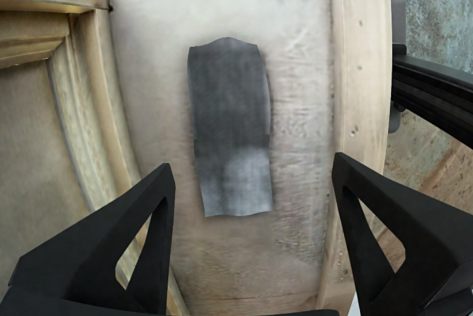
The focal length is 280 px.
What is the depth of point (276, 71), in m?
0.160
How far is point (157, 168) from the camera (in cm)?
10.6
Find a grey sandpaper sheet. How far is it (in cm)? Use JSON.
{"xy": [222, 102], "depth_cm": 16.2}
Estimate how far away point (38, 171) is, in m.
0.104
